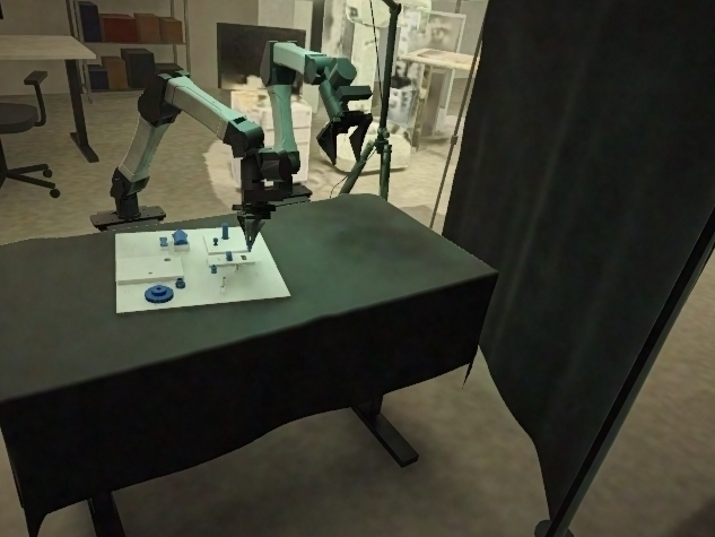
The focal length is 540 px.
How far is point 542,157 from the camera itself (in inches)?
80.07

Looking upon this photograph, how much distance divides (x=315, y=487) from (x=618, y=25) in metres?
1.606

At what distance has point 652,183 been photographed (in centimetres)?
135.5

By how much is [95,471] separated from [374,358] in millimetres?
680

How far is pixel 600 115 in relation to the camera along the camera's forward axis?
1.642 meters

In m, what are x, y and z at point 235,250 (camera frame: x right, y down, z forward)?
(-0.320, -0.045, 1.408)

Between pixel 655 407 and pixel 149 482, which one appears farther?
pixel 655 407

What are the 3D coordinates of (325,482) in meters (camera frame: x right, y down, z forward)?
(-0.104, 0.693, 1.710)

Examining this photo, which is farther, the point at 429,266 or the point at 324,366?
the point at 429,266

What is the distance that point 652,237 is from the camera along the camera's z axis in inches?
52.27

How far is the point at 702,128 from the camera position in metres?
1.184

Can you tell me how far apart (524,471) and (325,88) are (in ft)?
4.585

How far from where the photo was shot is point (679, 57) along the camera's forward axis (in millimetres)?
1318

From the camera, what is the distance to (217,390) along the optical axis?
1.117m

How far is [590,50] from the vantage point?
1.754 m

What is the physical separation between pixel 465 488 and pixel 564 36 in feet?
5.093

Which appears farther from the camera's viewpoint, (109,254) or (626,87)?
(626,87)
